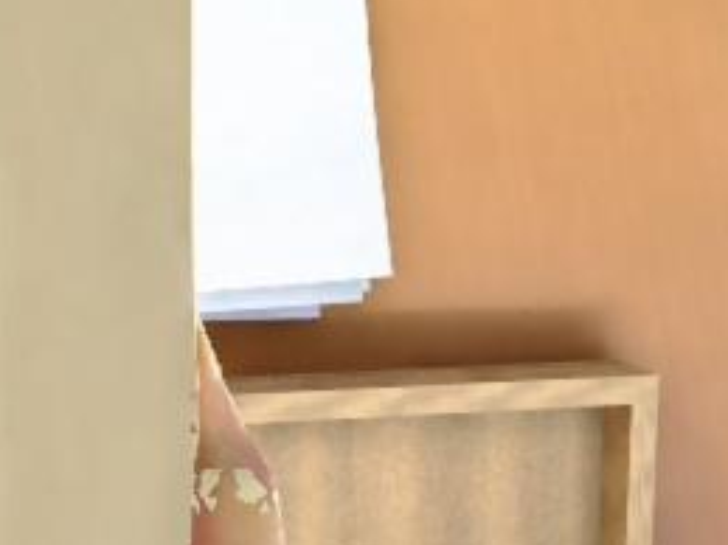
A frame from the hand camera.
Could you check which is nearer to the camera, point (164, 515) or point (622, 383)? Answer in a sentence.
Answer:
For point (164, 515) versus point (622, 383), closer to the camera is point (164, 515).
Point (482, 445) — depth in mm? Answer in a sentence.
Answer:
Seen from the camera, point (482, 445) lies at a depth of 555 mm.
I want to know how far point (608, 495) is from the camera. [mm] Answer in a sentence.
Answer:
The depth of point (608, 495) is 565 mm.
